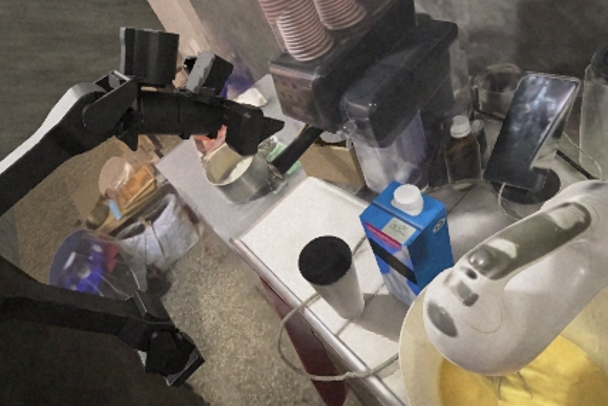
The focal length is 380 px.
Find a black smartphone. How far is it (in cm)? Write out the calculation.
Position in the image: (536, 151)
Edges: (511, 186), (552, 74)
Span in the image = √((552 - 511)² + (186 - 74)²) = 119 px
Real span ≈ 17.7 cm
Distance from the camera = focal length · real span / span in the image = 380 · 17.7 / 119 = 56.5 cm
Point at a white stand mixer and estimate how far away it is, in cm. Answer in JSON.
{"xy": [486, 328], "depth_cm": 29.9}
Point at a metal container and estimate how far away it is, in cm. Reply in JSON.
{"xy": [227, 171], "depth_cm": 125.5}
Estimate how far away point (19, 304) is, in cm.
46.1
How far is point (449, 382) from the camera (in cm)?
45.4
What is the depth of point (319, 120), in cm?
62.9
